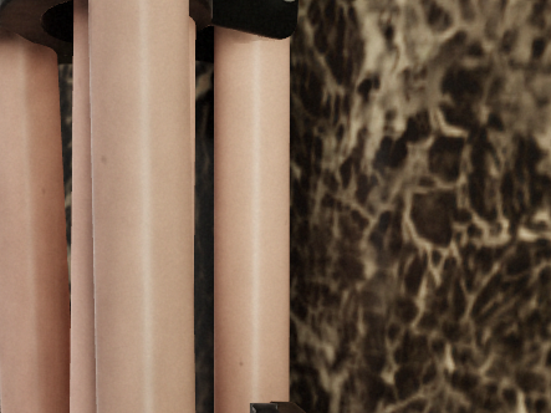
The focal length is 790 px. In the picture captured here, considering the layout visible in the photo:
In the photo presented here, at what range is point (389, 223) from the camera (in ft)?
0.471

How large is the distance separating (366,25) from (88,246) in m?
0.068

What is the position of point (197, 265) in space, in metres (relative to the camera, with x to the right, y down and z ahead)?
(-0.016, 0.012, 0.159)

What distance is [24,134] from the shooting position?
126mm

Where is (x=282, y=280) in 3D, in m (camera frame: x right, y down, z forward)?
(0.001, 0.012, 0.132)

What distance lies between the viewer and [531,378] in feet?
0.429

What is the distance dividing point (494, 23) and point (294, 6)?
3.2cm

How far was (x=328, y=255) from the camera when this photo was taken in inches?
5.81

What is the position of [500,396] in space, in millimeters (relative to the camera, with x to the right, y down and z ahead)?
(36, 31, 132)

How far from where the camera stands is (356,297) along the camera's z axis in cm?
14.4

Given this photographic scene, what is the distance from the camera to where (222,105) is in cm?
13.4

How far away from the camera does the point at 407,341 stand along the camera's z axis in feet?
0.458

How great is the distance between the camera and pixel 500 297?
134 millimetres

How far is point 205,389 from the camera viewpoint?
15.5cm

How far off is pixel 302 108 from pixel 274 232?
3.1 cm
